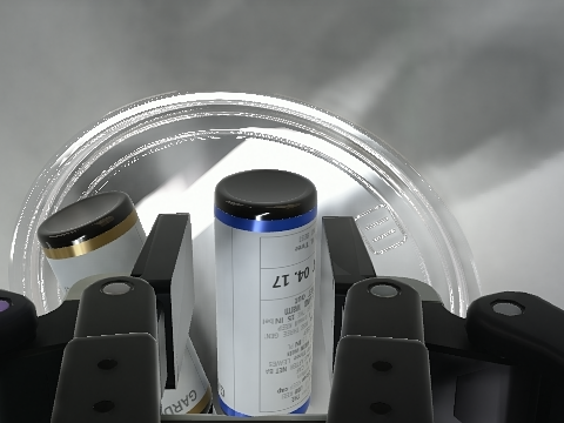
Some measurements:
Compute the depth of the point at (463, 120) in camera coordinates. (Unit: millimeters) The depth is 175 millimeters.
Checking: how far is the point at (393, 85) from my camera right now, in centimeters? About 17.4 centimeters from the camera.
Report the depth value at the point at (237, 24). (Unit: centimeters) 17.4 centimeters.
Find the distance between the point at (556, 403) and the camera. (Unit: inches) It's about 4.6 inches away.
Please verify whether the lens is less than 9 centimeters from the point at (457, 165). Nope
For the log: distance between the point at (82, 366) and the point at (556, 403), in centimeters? Around 7.1 centimeters.
